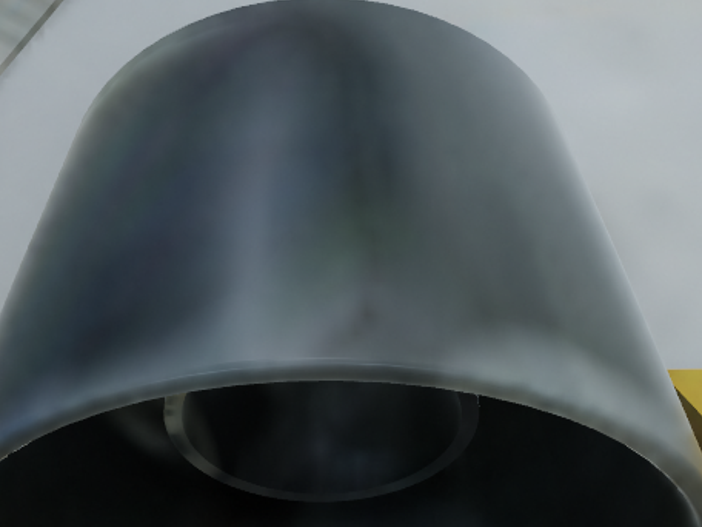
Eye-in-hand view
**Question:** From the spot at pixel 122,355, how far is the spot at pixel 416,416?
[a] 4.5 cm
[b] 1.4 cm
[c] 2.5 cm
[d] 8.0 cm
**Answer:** a

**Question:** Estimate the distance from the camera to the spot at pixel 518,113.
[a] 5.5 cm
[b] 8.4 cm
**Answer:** b

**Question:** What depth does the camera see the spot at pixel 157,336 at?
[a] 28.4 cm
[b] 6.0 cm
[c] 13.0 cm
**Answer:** b

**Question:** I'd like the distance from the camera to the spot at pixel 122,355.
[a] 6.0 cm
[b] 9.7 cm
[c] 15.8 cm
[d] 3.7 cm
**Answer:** a

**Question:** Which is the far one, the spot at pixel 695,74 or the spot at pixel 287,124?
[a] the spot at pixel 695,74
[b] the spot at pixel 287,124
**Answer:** a

